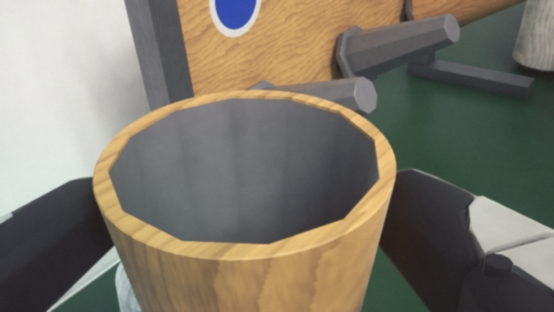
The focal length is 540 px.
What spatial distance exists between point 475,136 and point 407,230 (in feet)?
1.51

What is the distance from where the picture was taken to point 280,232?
5.06 inches

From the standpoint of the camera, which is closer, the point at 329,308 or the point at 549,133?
the point at 329,308

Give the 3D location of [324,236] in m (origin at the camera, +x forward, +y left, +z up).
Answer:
(0.076, -0.007, -0.011)

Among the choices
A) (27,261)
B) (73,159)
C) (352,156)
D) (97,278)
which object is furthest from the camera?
(73,159)

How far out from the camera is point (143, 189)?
10.6 cm

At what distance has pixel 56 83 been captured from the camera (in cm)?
41.2

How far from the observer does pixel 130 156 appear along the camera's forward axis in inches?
3.97

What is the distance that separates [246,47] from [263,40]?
0.02 metres

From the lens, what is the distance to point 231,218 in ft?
0.41

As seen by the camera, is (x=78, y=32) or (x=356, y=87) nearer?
(x=356, y=87)

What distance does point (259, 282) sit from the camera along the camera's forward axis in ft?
0.25

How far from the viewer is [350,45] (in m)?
0.44

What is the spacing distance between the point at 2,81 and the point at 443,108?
1.357ft

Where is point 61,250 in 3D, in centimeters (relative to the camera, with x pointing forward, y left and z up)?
(8.8, 3.5, -1.6)

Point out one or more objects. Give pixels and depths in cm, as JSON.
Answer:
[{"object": "hollow tapered cylinder", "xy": [173, 176], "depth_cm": 11.3}]

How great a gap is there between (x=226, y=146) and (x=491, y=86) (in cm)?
53.0

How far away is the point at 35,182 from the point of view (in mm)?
425
